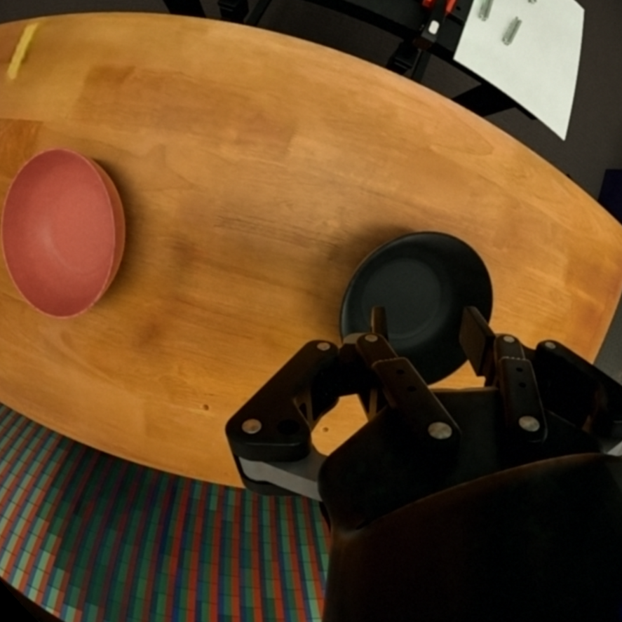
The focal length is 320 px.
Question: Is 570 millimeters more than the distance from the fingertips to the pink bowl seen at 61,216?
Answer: yep

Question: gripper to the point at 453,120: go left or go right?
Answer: From what I can see, right.

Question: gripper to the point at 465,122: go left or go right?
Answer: The point at 465,122? right.

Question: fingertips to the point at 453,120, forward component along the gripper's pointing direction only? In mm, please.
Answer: About 213 millimeters.

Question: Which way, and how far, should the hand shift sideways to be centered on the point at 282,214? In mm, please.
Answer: It comes to 118 millimeters to the left.

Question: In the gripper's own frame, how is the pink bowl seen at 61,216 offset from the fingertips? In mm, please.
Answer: The gripper should go 375 millimeters to the left, 69 millimeters up and 85 millimeters forward.

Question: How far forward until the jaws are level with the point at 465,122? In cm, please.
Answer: About 21.8 centimeters.

